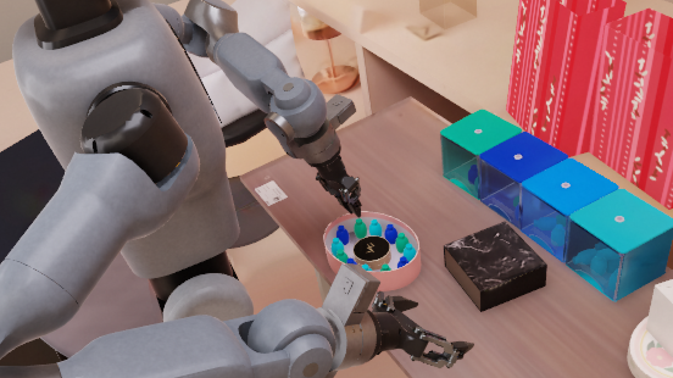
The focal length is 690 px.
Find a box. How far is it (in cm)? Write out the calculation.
Position in the image: (483, 265)
Edges: (456, 281), (533, 250)
Apparent size = √((533 − 456)² + (281 − 250)²) = 83 px
Physical size ≈ 14.6 cm
Distance = focal length × physical size ÷ apparent size = 690 × 14.6 ÷ 83 = 121.4 cm
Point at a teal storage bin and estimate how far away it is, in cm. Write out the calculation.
Position in the image: (617, 262)
Edges: (577, 211), (663, 275)
Apparent size = √((663 − 577)² + (275 − 211)²) = 107 px
Physical size ≈ 18.8 cm
Distance = focal length × physical size ÷ apparent size = 690 × 18.8 ÷ 107 = 121.2 cm
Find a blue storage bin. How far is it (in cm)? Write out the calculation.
Position in the image: (524, 159)
Edges: (488, 207), (536, 137)
Apparent size = √((536 − 488)² + (207 − 137)²) = 85 px
Physical size ≈ 16.5 cm
Distance = focal length × physical size ÷ apparent size = 690 × 16.5 ÷ 85 = 133.9 cm
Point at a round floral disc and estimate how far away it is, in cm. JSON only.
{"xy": [643, 363], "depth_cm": 104.4}
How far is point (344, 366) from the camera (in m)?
0.79
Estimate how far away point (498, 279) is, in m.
1.19
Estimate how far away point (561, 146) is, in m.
1.35
